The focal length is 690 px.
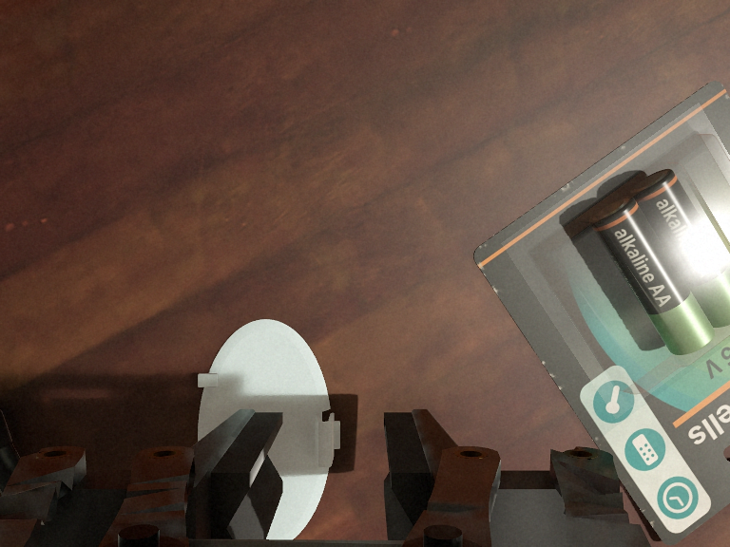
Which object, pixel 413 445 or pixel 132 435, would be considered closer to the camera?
pixel 413 445

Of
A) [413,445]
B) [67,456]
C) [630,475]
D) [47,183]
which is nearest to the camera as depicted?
[67,456]

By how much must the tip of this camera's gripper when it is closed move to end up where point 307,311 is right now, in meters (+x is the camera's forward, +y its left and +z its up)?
(0.016, 0.008, 0.037)

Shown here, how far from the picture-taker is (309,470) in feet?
0.67

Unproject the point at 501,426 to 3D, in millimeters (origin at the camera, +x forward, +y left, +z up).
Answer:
(212, -42, -47)

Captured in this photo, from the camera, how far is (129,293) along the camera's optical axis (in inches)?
7.63

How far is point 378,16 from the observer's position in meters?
0.20

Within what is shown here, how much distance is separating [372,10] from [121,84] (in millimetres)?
73

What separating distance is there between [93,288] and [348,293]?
2.80 inches

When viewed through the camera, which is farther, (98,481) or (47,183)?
(47,183)

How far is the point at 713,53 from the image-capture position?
0.21 m

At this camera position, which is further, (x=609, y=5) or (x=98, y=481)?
(x=609, y=5)

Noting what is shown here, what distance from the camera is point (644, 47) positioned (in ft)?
0.68

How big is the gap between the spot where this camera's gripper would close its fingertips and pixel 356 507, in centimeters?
3.2

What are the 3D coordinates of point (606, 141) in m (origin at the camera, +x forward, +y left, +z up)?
(0.209, -0.073, 0.040)

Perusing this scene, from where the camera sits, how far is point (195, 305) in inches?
7.74

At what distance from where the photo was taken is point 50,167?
0.19 meters

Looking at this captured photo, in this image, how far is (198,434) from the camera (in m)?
0.20

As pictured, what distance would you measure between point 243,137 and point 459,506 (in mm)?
129

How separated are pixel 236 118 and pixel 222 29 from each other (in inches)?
0.95

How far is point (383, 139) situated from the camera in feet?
0.66

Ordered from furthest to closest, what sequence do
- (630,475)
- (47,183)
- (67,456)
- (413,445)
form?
(630,475)
(47,183)
(413,445)
(67,456)

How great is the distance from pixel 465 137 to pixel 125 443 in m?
0.13

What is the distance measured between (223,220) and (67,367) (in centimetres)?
5.9

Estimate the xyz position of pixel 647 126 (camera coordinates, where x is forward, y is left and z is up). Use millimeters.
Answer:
(210, -86, 44)

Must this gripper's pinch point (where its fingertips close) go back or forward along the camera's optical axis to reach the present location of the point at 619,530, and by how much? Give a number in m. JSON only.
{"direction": "back", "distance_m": 0.094}

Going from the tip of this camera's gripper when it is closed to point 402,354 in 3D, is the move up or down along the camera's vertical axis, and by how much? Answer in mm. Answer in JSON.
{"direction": "up", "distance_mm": 24}
